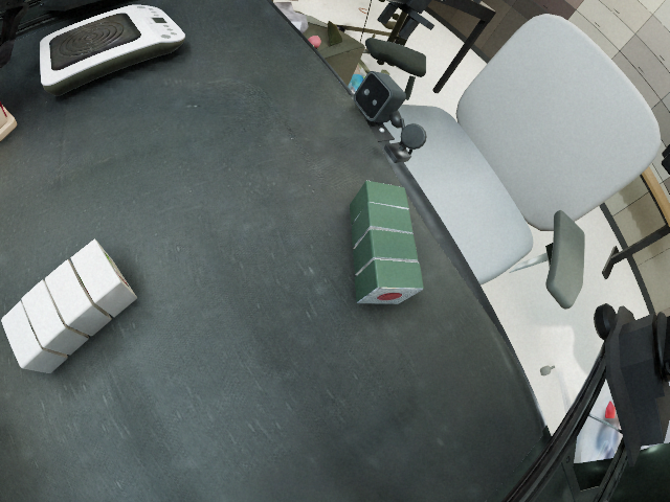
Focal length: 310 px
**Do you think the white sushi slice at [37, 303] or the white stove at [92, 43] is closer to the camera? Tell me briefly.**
It's the white sushi slice.

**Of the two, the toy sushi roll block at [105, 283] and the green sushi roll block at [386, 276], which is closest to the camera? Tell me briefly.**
The toy sushi roll block, by the look of it.

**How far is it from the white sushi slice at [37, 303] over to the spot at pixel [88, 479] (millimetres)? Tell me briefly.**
I get 118 mm.

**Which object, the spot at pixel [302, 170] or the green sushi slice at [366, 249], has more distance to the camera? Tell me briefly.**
The spot at pixel [302, 170] is the farther one.

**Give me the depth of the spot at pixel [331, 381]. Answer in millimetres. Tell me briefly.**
Approximately 199 mm.

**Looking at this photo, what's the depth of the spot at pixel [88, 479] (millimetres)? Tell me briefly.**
It's about 114 mm away.

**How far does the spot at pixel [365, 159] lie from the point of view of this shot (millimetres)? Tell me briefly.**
About 299 mm.

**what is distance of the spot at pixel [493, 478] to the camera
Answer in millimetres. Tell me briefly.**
Looks like 195 mm.

